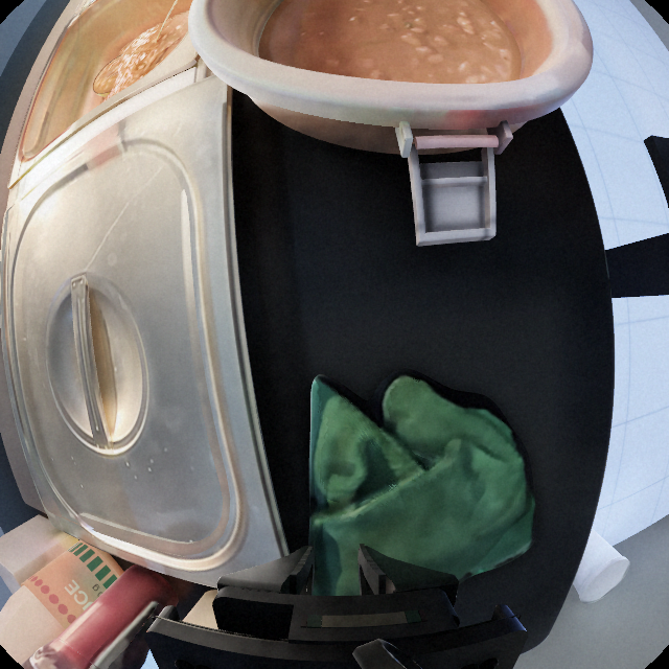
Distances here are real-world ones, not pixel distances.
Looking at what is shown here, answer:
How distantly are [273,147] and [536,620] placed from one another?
16.95 inches

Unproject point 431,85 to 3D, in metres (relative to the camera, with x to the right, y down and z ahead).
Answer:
(0.034, -0.086, 0.081)

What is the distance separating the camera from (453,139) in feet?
0.308

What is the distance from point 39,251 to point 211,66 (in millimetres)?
220

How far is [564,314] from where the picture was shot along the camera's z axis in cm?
14.7

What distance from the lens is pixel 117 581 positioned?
0.164 meters

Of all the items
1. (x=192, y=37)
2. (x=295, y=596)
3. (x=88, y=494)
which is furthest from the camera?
(x=88, y=494)

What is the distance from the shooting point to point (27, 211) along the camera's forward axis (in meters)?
0.172

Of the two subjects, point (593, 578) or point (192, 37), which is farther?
point (593, 578)

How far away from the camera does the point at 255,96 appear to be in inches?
3.92

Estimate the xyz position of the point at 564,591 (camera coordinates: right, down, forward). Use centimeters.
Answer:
(19.9, 22.1, 15.3)

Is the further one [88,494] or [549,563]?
[88,494]

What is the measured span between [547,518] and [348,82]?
0.264m

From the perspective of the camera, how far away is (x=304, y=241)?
16.3 centimetres

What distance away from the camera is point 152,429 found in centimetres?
16.5

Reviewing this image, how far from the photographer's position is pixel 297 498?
172 mm

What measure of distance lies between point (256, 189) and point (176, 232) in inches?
2.05

